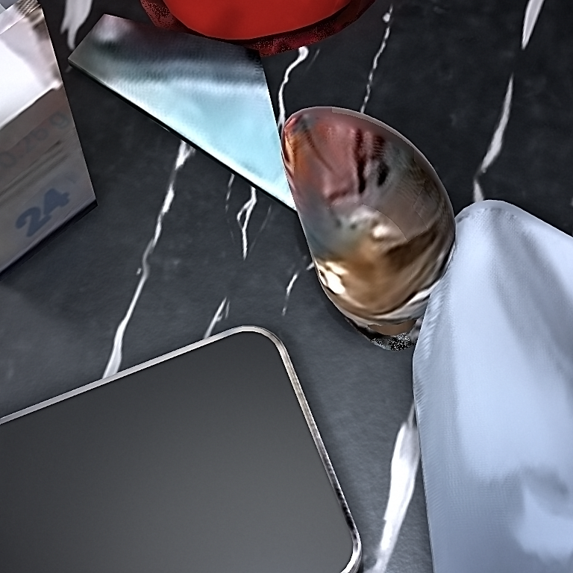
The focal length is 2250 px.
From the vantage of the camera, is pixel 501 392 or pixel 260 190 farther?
pixel 260 190

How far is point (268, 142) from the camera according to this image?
62.7cm

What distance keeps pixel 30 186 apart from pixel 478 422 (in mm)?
133

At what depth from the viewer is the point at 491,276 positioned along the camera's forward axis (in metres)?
0.594

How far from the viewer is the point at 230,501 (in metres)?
0.579

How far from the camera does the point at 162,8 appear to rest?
65.2cm

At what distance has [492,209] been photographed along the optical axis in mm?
602

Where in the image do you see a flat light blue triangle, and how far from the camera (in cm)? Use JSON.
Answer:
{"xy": [190, 106], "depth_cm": 63.3}

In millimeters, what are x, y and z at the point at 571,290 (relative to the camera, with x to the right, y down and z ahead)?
(75, 1, 591)

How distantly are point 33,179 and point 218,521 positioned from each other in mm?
102

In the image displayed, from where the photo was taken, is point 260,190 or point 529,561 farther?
point 260,190

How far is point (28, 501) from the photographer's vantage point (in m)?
0.582

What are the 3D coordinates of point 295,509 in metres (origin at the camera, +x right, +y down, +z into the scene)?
(0.002, 0.057, 0.577)

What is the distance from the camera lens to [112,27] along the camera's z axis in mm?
645

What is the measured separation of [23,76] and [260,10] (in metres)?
0.105

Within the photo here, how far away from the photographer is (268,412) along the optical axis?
0.589m

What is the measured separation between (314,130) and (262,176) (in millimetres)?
49
